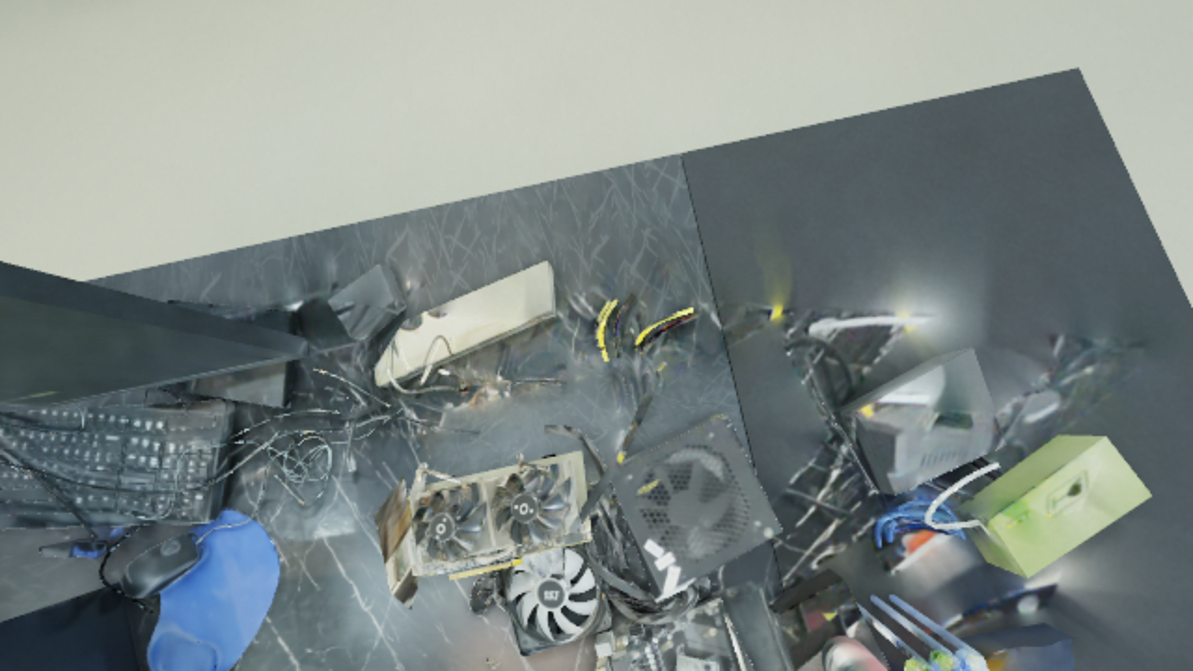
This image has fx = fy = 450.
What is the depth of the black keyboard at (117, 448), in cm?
67.8
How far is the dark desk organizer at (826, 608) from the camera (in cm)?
51.1
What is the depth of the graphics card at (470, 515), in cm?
54.5
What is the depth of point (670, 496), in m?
0.513
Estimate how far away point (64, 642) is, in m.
0.570
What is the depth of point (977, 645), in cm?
50.8
